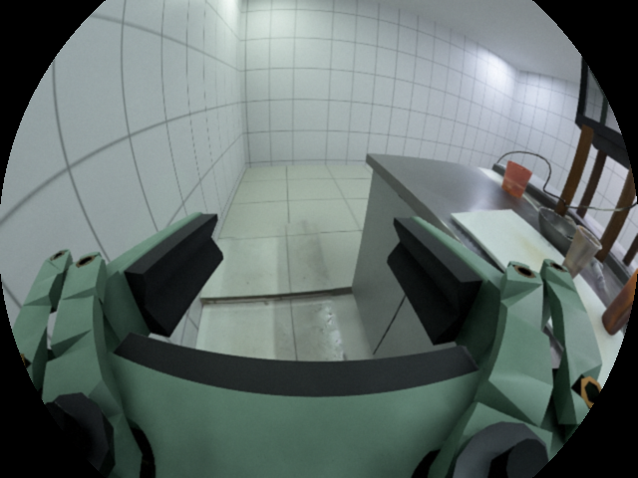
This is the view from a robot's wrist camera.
I need to know: is pixel column 478, row 220 nearer the camera than pixel column 380, row 337 is?
Yes
I'd like the distance from the camera to the beige cup at column 566, row 261. Report lengths in centimeters.
The camera is 25.4 cm from the beige cup at column 566, row 261.
Q: distance between pixel column 478, row 220 and pixel column 478, row 180, in centimeters?
45.7 cm
Which of pixel column 416, row 286 and pixel column 478, row 180 is at the front, depth-wise?
Going with pixel column 416, row 286.
is the camera less than 90 cm away from pixel column 406, row 214
Yes
Find the distance between pixel column 516, row 210 and the camera. Report lengths in centimeters.
That's 52.0 cm.
From this vantage point, how far off is pixel column 406, row 313, in centimeters?
Roughly 62.9 cm.
what is distance between pixel column 380, row 337 and the beige cup at column 566, row 261
Report lengths in centimeters.
Around 73.6 cm.
